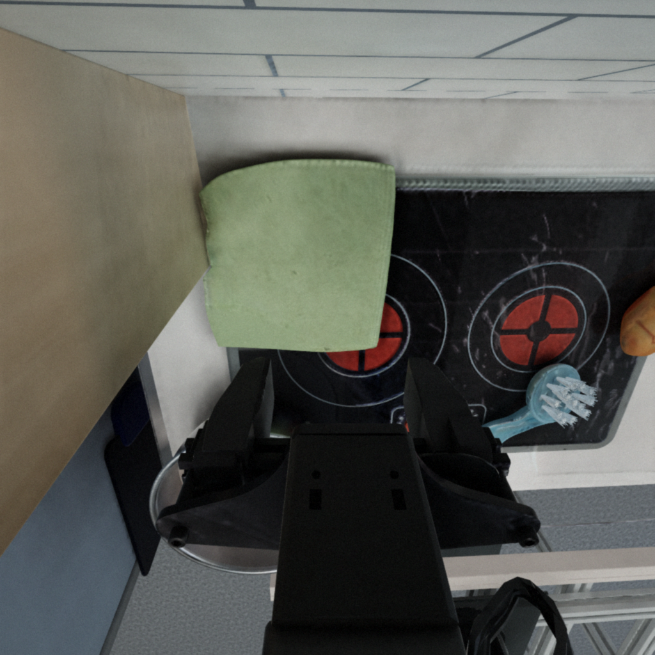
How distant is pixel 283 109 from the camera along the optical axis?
0.193 m

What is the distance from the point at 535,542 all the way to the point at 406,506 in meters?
0.055

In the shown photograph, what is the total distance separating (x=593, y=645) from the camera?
1.858ft

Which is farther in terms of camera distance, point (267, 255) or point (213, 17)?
point (267, 255)

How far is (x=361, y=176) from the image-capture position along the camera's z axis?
0.199m

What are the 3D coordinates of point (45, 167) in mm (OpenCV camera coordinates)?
(-56, -32, 78)

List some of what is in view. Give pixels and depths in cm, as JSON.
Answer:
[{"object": "light blue brush", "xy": [557, 381], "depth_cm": 25.3}, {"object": "green cloth", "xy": [297, 228], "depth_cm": 20.8}]

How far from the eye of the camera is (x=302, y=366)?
9.95 inches

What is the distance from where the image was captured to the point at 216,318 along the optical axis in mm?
227

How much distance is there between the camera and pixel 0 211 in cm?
6.6

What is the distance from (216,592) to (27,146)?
166.0 centimetres

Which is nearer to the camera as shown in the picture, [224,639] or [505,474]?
[505,474]

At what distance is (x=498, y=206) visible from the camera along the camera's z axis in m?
0.216

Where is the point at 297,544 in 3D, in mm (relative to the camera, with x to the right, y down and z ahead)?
(-5, 36, 66)

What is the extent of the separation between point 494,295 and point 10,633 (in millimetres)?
350

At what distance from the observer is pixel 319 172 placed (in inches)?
7.74

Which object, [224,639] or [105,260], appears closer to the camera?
[105,260]

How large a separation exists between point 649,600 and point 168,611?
1.534 m
